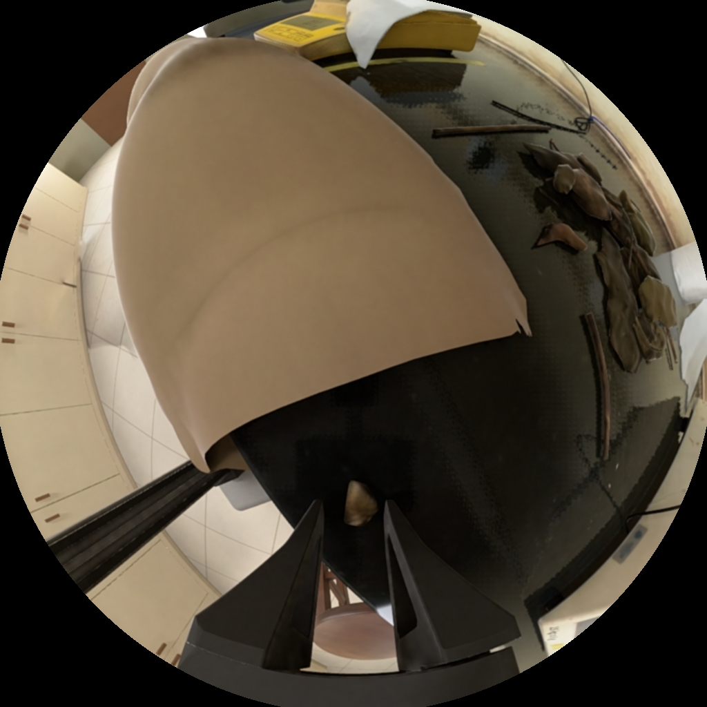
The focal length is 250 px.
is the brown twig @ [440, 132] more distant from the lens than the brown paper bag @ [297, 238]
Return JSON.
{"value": true}
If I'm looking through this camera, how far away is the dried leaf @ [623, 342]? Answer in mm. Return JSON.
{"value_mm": 101}
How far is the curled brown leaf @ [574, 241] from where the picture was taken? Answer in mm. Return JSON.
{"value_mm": 103}
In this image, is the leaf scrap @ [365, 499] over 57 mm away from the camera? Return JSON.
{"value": true}
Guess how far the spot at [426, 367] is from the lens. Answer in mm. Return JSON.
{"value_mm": 106}
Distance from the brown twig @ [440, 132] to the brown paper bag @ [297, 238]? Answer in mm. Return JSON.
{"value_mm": 145}
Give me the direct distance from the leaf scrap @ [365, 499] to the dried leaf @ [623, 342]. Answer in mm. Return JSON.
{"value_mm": 199}
